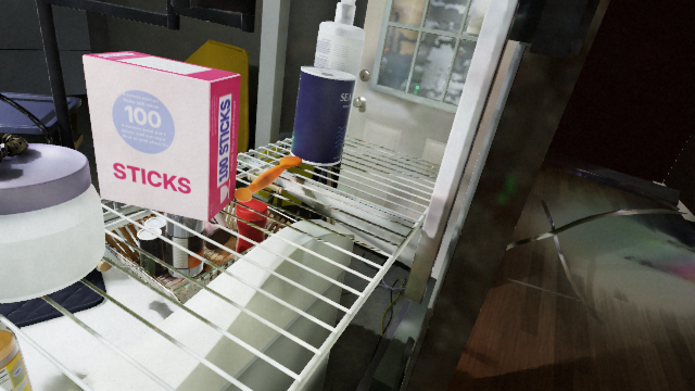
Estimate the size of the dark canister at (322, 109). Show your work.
Actual span ≈ 15.4 cm
Opposite edges: (313, 165), (329, 68)
Span in the image = √((329 - 313)² + (165 - 68)²) = 98 px
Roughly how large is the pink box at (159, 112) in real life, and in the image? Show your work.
Actual span ≈ 15.2 cm
Opposite edges: (155, 209), (162, 57)
Span in the image = √((162 - 155)² + (209 - 57)²) = 152 px
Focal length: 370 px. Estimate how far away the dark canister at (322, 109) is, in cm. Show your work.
Depth = focal length × actual span / span in the image = 370 × 15.4 / 98 = 58.1 cm
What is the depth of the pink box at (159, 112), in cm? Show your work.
Depth = focal length × actual span / span in the image = 370 × 15.2 / 152 = 37.0 cm
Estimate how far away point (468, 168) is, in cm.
181.9
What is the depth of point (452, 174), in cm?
43.3
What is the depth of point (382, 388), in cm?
147.3
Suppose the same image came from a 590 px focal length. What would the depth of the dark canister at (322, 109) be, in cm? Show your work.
Depth = focal length × actual span / span in the image = 590 × 15.4 / 98 = 92.7 cm
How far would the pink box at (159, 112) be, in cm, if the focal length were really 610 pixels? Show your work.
Depth = focal length × actual span / span in the image = 610 × 15.2 / 152 = 61.0 cm
